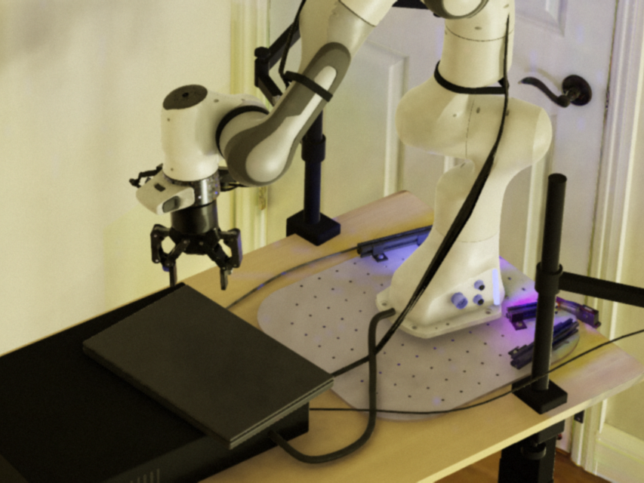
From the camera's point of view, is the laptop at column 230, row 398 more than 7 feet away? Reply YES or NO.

YES.

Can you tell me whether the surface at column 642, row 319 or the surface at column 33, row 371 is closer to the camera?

The surface at column 33, row 371.

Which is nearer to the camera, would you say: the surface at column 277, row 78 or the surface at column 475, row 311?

The surface at column 475, row 311.

